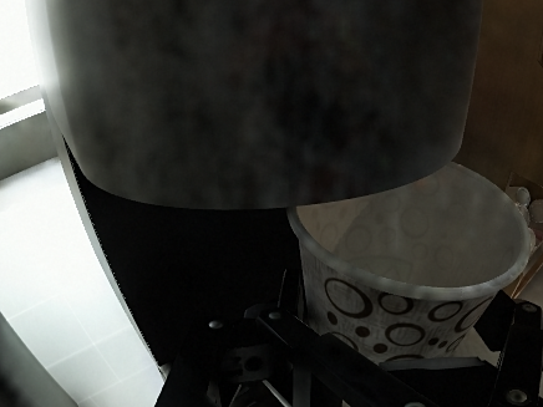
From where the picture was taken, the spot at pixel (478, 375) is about 8 centimetres away.
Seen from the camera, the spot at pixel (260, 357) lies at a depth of 10 centimetres.
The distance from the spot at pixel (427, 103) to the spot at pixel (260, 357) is 9 centimetres.
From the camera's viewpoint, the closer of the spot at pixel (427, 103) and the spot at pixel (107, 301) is the spot at pixel (427, 103).
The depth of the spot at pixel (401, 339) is 10 centimetres.
